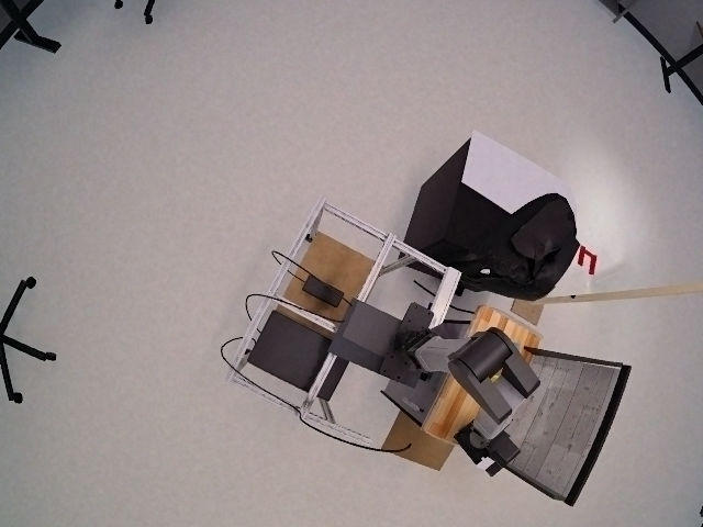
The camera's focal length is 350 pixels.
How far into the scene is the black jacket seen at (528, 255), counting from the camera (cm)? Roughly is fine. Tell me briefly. It's 97 cm away.
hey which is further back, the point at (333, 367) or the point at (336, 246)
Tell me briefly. It would be the point at (336, 246).
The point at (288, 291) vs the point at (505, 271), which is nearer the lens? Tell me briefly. The point at (505, 271) is the nearer one.
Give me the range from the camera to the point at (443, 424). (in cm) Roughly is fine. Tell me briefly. The camera is 87 cm from the point at (443, 424).
